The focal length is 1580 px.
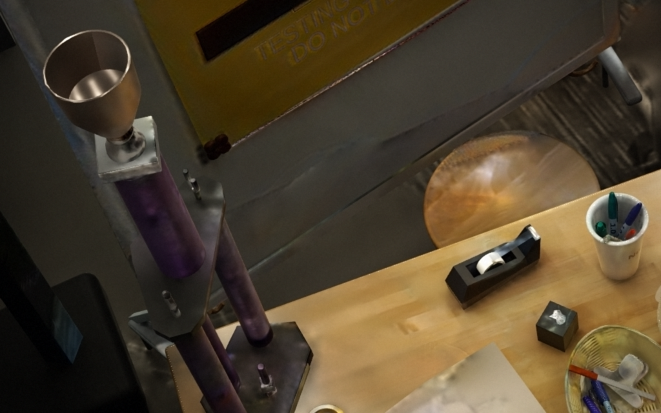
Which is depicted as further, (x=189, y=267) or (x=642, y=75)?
(x=642, y=75)

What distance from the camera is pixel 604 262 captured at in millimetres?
2402

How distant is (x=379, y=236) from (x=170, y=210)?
1801 millimetres

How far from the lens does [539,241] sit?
7.973 feet

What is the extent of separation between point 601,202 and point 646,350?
0.231m

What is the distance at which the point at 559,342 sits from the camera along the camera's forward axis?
2368mm

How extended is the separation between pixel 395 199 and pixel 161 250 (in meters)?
1.800

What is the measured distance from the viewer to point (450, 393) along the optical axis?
2383 mm

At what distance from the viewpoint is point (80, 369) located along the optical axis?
3476mm

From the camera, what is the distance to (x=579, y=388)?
2324 millimetres

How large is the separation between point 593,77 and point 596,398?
5.397ft

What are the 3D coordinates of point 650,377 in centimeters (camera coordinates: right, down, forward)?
(47.1, 25.2, 232.7)

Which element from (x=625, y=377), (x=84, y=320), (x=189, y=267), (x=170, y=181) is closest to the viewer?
(x=170, y=181)

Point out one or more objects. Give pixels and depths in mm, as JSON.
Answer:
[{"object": "black tape dispenser", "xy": [480, 271], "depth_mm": 2439}]

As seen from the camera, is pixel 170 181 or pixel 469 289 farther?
pixel 469 289

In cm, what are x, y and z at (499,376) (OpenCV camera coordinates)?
(25.6, 25.7, 238.4)

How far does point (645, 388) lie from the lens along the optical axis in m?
2.324

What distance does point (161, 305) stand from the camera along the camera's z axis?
6.665 feet
